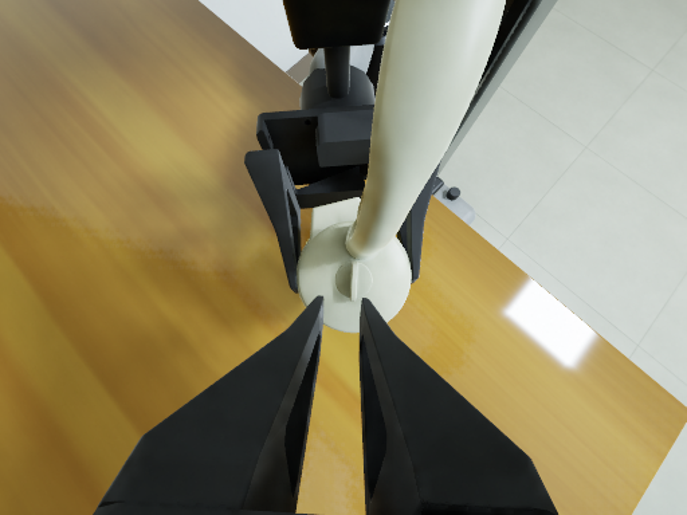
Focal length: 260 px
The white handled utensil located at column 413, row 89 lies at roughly 2.2 in from the camera.
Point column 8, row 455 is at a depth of 8.8 in.
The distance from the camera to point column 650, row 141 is 45.5 in.
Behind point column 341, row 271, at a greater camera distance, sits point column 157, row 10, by 7.9 in.
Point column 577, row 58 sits 49.6 in from the camera.
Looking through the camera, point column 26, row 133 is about 11.6 in away.
